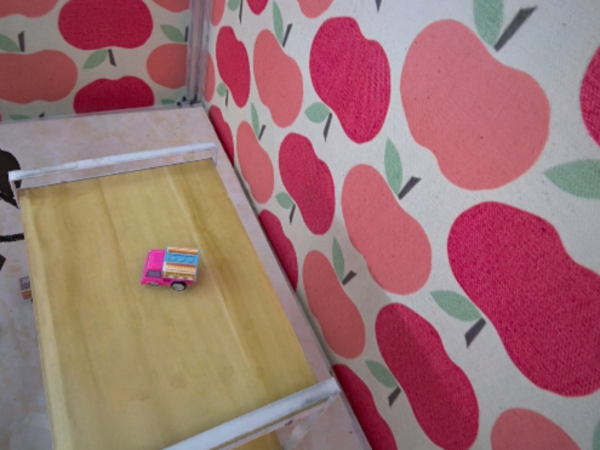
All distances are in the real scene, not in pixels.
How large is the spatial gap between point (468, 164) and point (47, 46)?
86.9 cm

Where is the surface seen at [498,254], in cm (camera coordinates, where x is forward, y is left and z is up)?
(44.1, -19.3, -2.8)

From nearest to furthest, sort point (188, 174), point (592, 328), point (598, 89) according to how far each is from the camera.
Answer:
point (598, 89) < point (592, 328) < point (188, 174)

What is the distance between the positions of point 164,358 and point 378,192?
0.343 meters

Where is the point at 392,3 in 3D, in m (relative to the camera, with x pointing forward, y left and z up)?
(0.493, -0.104, 0.251)

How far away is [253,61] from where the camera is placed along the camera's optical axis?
81.3cm

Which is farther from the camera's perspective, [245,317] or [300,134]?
[300,134]

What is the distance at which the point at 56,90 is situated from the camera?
961 millimetres

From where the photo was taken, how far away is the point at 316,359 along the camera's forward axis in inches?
29.43

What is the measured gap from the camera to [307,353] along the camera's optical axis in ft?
2.461

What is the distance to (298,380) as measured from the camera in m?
0.374

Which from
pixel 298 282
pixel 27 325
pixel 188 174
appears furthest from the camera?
pixel 298 282

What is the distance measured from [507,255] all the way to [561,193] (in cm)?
8.2

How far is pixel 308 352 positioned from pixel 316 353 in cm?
1.5

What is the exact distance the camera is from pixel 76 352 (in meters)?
0.344

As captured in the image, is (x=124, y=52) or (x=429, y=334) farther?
(x=124, y=52)

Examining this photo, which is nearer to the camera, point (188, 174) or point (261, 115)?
point (188, 174)

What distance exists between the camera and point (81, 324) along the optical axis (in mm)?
358

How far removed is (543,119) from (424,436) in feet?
1.394

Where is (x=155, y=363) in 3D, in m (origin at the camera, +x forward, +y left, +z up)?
(0.354, 0.115, -0.110)

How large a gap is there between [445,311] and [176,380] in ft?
1.032

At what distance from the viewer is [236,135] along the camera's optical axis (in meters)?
0.956

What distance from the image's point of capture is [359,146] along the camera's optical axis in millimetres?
597
